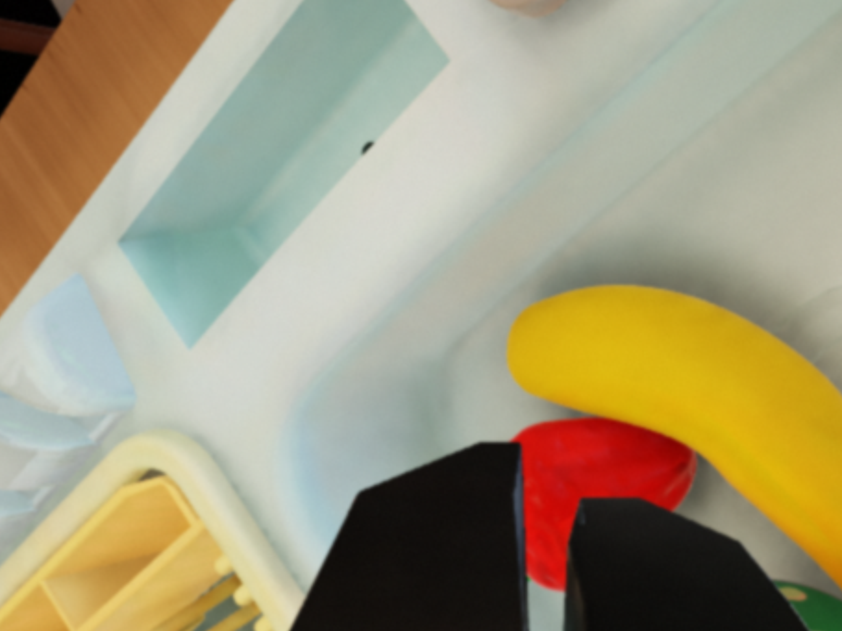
**Check the distance from my fingertips to the yellow banana toy at pixel (817,470). Report lengths in mm.**
127

**Should you shift left or right to be lined up with the yellow dish rack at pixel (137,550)?**
left

**Is the yellow dish rack still farther away than 280 mm along the line the tool tip is pointing?**
No

**Gripper needs to go left or right to reach the spot at (78,454)?**
left

